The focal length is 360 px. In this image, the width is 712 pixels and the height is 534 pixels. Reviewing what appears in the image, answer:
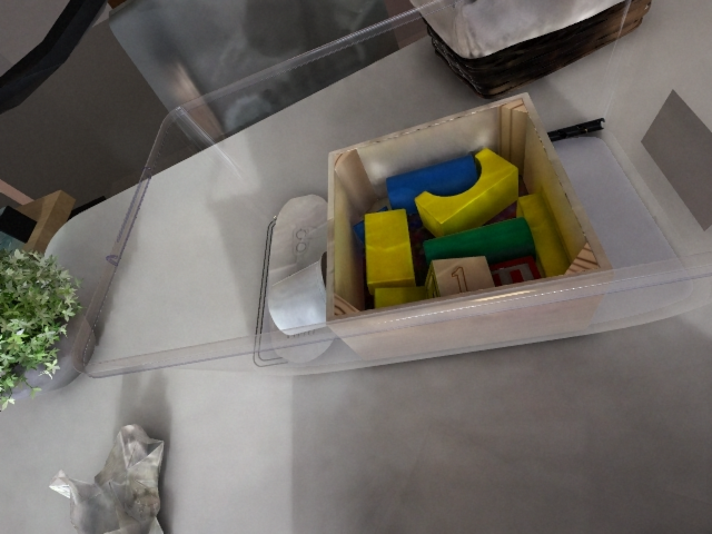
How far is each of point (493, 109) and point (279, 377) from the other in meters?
0.23

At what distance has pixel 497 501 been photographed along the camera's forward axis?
0.590 feet

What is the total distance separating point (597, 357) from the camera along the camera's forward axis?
19.7 centimetres

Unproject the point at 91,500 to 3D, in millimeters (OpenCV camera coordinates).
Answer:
(-163, 143, 223)

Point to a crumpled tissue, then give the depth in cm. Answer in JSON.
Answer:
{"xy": [130, 492], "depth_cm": 22.9}

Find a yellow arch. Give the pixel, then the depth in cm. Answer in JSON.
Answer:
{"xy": [468, 210], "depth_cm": 22.8}

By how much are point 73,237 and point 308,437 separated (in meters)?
0.41

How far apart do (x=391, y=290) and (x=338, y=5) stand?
71.7 cm

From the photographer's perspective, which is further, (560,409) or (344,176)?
(344,176)

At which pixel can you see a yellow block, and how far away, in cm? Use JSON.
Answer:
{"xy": [395, 269], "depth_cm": 22.4}

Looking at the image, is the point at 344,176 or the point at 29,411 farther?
the point at 29,411

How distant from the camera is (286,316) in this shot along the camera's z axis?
8.94 inches

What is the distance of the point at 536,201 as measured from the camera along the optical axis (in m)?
0.22

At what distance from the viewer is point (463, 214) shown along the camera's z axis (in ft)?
0.75

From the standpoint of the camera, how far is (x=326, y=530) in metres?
0.20

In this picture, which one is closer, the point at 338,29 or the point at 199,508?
the point at 199,508

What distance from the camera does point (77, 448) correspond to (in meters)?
0.28

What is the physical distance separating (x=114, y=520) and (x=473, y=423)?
0.23 metres

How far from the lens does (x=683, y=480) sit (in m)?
0.16

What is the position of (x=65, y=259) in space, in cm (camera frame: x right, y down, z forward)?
(-34.2, -0.9, 42.6)
